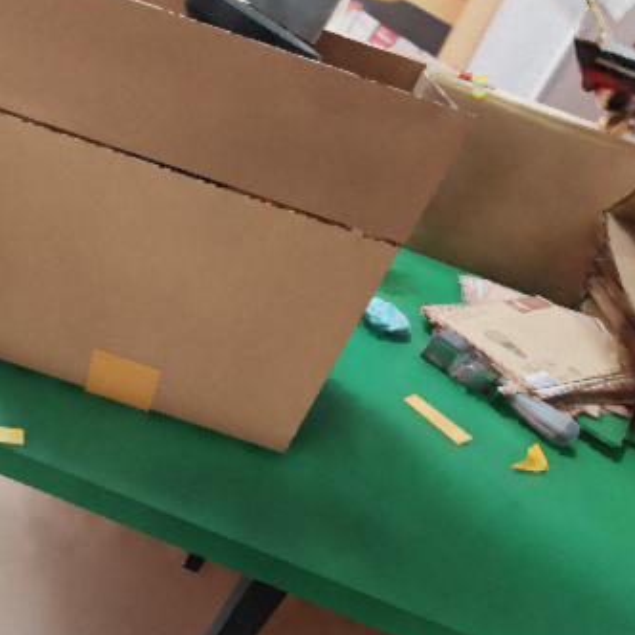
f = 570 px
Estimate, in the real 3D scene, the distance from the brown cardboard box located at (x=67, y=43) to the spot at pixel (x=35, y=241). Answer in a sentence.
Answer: The Euclidean distance from the brown cardboard box located at (x=67, y=43) to the spot at pixel (x=35, y=241) measures 0.101 m.
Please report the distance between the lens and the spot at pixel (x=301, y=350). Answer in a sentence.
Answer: The spot at pixel (x=301, y=350) lies at roughly 0.321 m from the camera.
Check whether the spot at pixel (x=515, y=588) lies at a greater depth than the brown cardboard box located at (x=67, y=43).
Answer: Yes.
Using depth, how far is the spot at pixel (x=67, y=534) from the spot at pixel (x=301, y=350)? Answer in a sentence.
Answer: The distance from the spot at pixel (x=67, y=534) to the spot at pixel (x=301, y=350) is 0.891 m.
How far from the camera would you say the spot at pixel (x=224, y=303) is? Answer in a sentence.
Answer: The spot at pixel (x=224, y=303) lies at roughly 0.303 m from the camera.
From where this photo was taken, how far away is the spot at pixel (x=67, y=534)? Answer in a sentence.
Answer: In this image, the depth of the spot at pixel (x=67, y=534) is roughly 0.971 m.
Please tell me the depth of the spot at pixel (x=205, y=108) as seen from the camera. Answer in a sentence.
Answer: The camera sees the spot at pixel (x=205, y=108) at a depth of 0.251 m.
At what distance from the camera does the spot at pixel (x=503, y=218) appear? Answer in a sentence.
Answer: From the lens, the spot at pixel (x=503, y=218) is about 0.737 m away.
